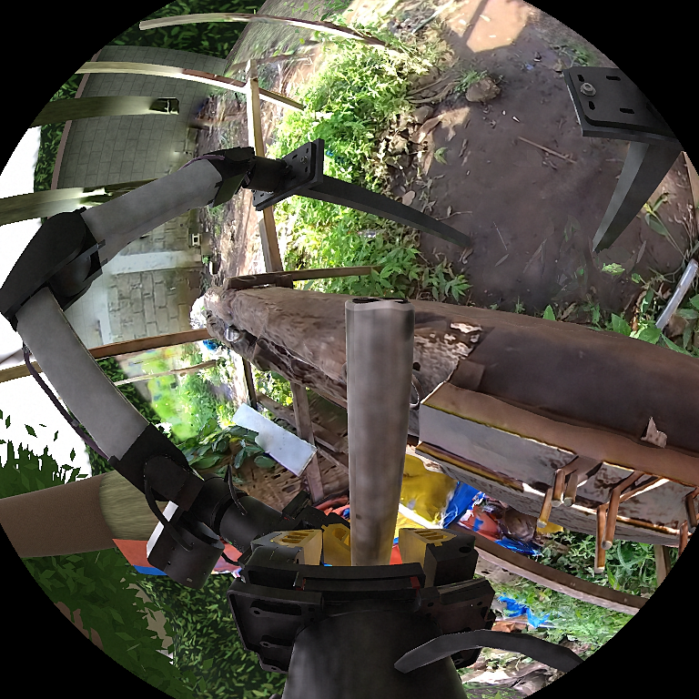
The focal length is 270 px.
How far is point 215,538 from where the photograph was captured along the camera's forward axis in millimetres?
203

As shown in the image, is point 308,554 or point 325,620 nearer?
point 325,620

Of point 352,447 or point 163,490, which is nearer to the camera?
point 352,447

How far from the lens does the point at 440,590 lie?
6.8 cm

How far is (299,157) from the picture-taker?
0.35 meters

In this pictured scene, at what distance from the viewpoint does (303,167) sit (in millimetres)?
347

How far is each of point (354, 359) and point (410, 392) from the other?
2.7cm

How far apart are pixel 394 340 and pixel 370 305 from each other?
15mm

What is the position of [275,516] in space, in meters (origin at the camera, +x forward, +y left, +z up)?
(0.201, 0.066, -0.148)

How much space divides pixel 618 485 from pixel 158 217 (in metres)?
0.53

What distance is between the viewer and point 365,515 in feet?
0.39

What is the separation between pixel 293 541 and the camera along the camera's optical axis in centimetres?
11.4

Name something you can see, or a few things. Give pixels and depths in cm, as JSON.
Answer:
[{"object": "long grey pipe", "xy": [391, 328], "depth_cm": 9.2}, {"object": "white board", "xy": [285, 450], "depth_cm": 89.5}, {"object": "long pegged rack", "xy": [452, 422], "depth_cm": 22.1}]

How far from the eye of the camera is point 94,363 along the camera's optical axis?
169 millimetres

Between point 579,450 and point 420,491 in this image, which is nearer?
point 579,450

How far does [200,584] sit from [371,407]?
273 mm

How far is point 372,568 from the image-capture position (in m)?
0.08

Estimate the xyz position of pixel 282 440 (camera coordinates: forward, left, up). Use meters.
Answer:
(0.943, 0.249, -0.341)
